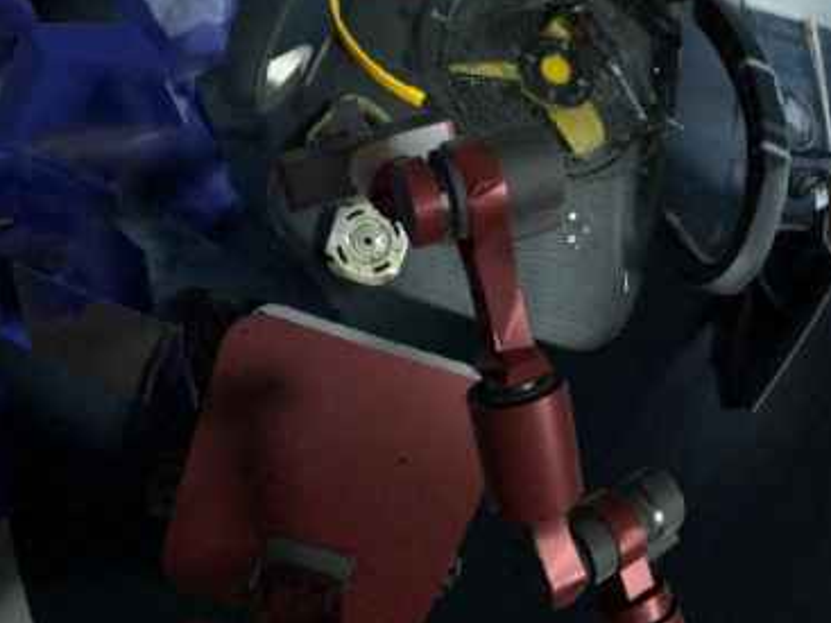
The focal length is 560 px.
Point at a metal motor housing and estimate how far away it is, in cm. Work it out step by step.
Location: (372, 241)
Edges: (331, 229), (405, 254)
Apparent size = √((405 - 331)² + (254 - 229)²) = 78 px
Real size ≈ 8.8 cm
Depth = focal length × real size / apparent size = 560 × 8.8 / 78 = 63.2 cm
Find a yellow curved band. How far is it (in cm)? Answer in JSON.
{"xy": [361, 55], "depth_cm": 65.1}
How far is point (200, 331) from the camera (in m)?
1.14
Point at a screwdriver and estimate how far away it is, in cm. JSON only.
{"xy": [598, 37], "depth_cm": 63.4}
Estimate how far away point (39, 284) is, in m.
0.53
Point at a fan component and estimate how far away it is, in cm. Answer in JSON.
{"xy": [576, 87], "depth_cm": 64.8}
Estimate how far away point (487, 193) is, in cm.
32.5
